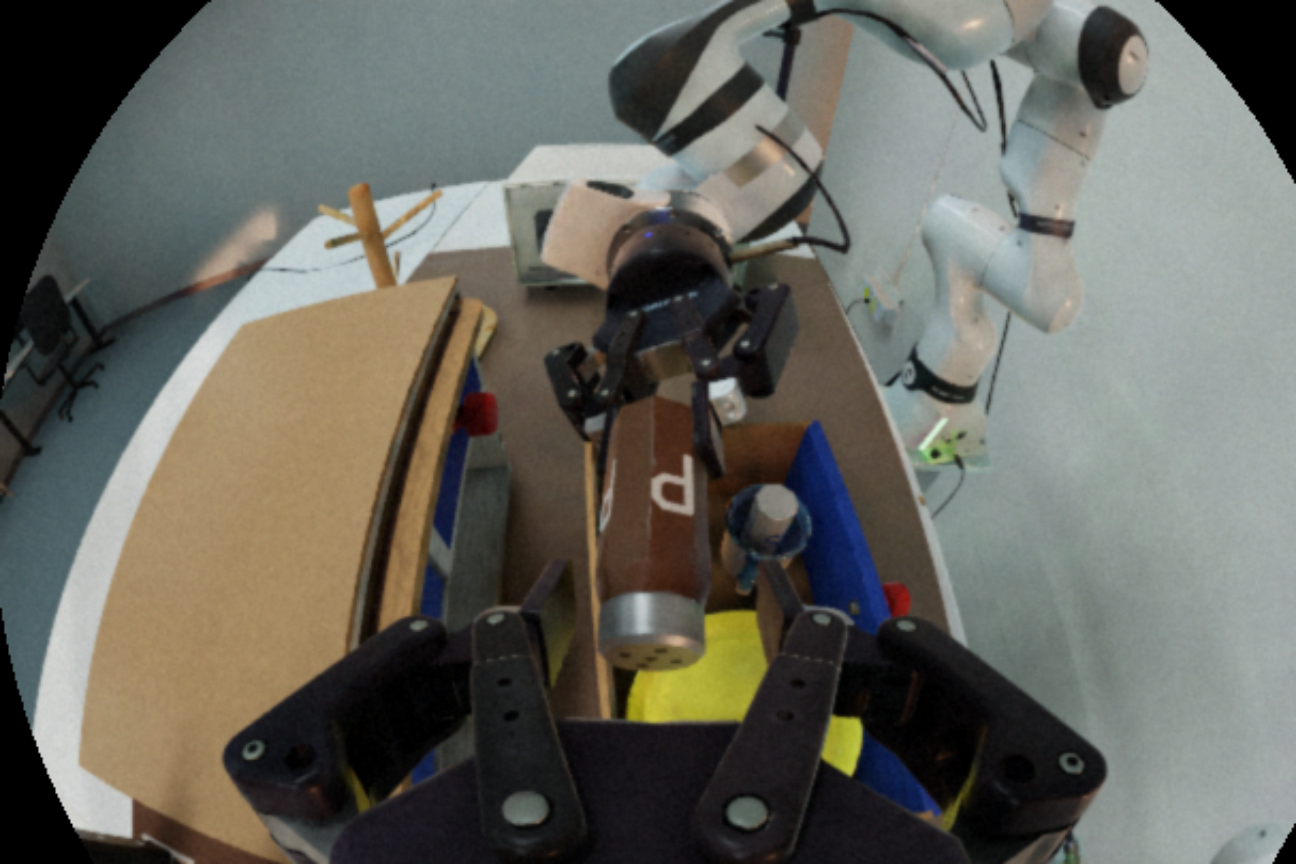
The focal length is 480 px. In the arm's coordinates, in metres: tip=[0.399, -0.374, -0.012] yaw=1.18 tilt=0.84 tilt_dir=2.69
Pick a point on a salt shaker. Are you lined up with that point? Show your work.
Salt shaker: at (756, 530)
Where the gripper would land, going straight down: (664, 606)
Gap right in the image: about 0.082 m
Gap up in the image: about 0.141 m
Image right, in the arm's axes = (cos(yaw), sin(yaw)) = (cos(1.18), sin(1.18)) = (0.381, 0.925)
Image up, in the arm's axes = (-sin(yaw), cos(yaw)) = (-0.925, 0.381)
Move = gap right * image right + gap up * image up = 0.082 * (0.381, 0.925) + 0.141 * (-0.925, 0.381) = (-0.099, 0.130) m
New position = tip + move = (0.399, -0.374) + (-0.099, 0.130) = (0.300, -0.244) m
Length of the move = sqrt((-0.099)^2 + 0.130^2) = 0.163 m
Lined up (within 0.02 m)? 0.163 >= 0.02, so no
